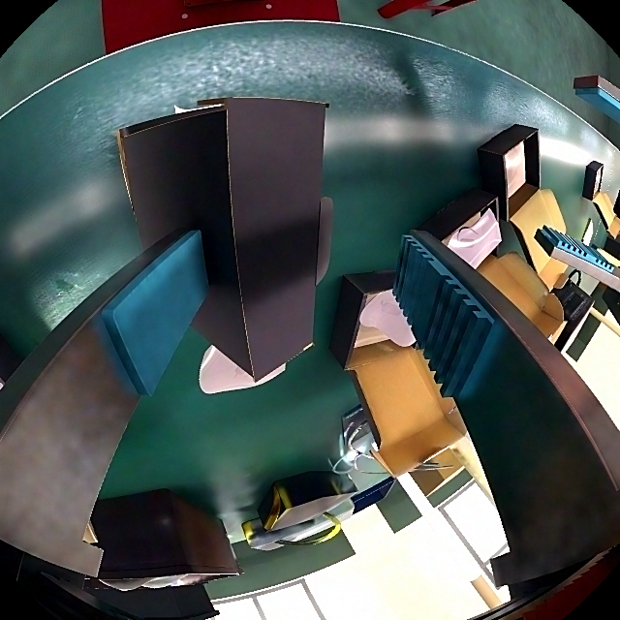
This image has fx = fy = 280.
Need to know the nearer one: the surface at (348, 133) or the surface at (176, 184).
the surface at (176, 184)
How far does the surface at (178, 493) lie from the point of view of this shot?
0.363 meters
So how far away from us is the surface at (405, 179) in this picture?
0.216 meters
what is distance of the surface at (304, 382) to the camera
0.313 meters
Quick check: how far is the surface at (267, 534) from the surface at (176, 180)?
0.786 meters
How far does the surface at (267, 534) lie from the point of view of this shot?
0.545 meters
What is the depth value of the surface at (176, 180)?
0.076 meters
